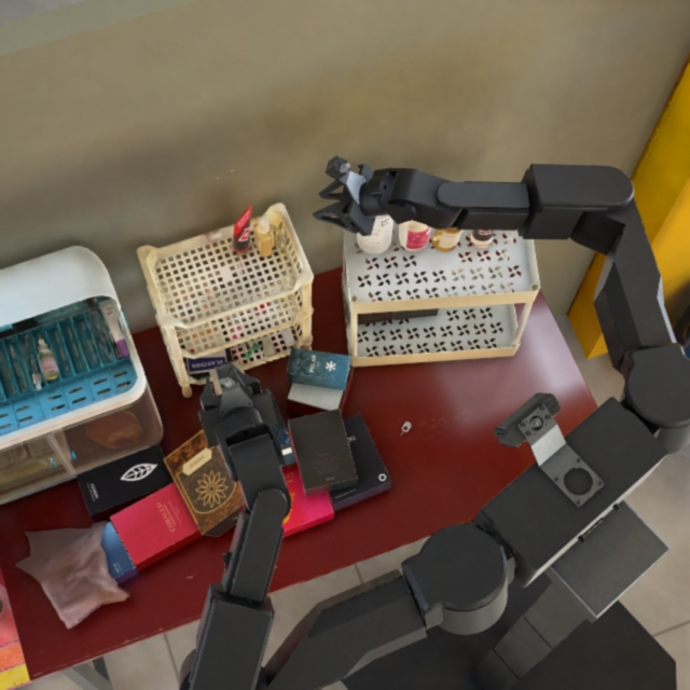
(1) How far off is the dark grey box at (311,449) from whoever took this picture?
Solution: 2.22 metres.
(2) What is the distance between the camera and the pinkish red box at (166,516)?
Solution: 2.21 metres.
(3) What distance separates the black box at (108,499) from the camera?
Solution: 2.23 metres.
(4) Estimate the camera's range to the spot at (391,490).
Solution: 2.29 metres.
